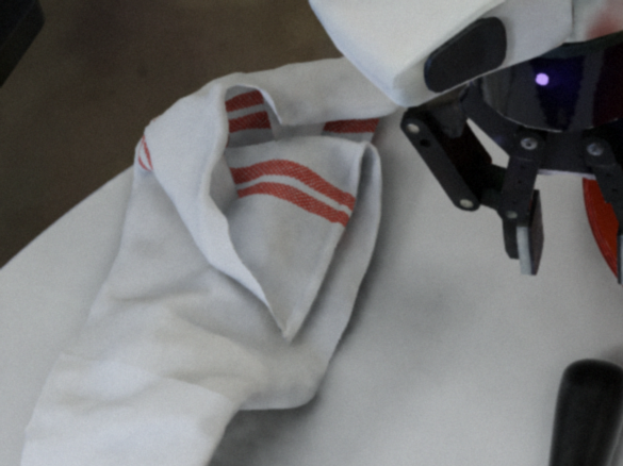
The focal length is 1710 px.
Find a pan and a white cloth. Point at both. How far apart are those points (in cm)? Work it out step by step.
Pan: pixel (588, 395), depth: about 78.4 cm
White cloth: pixel (230, 236), depth: about 84.7 cm
Gap across the image: about 18.5 cm
Depth gap = 84.7 - 78.4 = 6.3 cm
Straight-line distance = sqrt(gap across the image^2 + depth gap^2) = sqrt(18.5^2 + 6.3^2) = 19.5 cm
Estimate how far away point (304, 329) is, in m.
0.84
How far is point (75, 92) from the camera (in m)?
2.02
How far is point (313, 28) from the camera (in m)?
2.03
